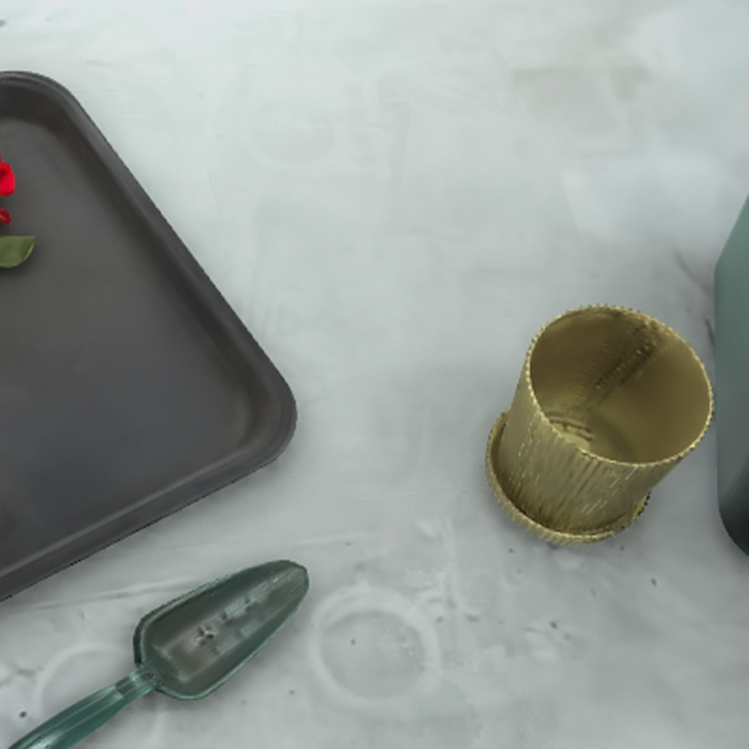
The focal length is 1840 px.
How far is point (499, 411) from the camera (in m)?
1.030
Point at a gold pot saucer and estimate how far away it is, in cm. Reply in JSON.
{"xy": [573, 538], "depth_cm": 97.3}
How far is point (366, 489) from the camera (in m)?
0.995
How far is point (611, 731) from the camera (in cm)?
93.4
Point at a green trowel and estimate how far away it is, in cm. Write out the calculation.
Pixel: (203, 622)
Edge pixels: (46, 719), (308, 588)
Size in the image = sqrt((308 - 46)^2 + (719 - 588)^2) = 293 px
Physical size ≈ 15.0 cm
Depth = focal length * physical size / size in the image = 1840 * 15.0 / 293 = 94.2 cm
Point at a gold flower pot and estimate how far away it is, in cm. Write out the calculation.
Pixel: (573, 394)
Edge pixels: (509, 496), (673, 331)
Size in the image = sqrt((673 - 509)^2 + (496 - 331)^2) = 233 px
Physical size ≈ 12.3 cm
Depth = focal length * physical size / size in the image = 1840 * 12.3 / 233 = 97.1 cm
